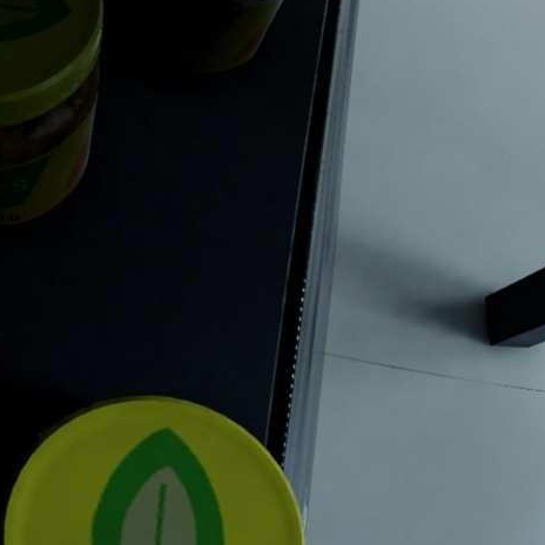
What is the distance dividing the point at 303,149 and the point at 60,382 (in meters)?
0.138

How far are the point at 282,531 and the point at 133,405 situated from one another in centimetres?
4.1

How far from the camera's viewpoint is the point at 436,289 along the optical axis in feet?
1.494

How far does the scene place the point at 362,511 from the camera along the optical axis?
1.236 feet

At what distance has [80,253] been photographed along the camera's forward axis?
0.206m

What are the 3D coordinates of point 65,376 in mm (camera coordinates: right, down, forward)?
(-69, 36, 191)

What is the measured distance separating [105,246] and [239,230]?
0.052 m

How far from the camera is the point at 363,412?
401mm

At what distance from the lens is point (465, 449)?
41.7 centimetres

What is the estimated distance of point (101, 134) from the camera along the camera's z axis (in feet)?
0.732

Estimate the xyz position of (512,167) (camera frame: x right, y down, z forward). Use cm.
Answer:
(23.0, -9.8, 53.3)

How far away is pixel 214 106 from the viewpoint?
0.245m

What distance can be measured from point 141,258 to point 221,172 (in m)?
0.050

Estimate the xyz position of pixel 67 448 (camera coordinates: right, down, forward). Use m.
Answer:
(-0.041, 0.035, 0.111)

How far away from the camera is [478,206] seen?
50.0 cm

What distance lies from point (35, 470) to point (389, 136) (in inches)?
17.28

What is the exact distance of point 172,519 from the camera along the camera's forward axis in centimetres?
11.3

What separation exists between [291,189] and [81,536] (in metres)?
0.169
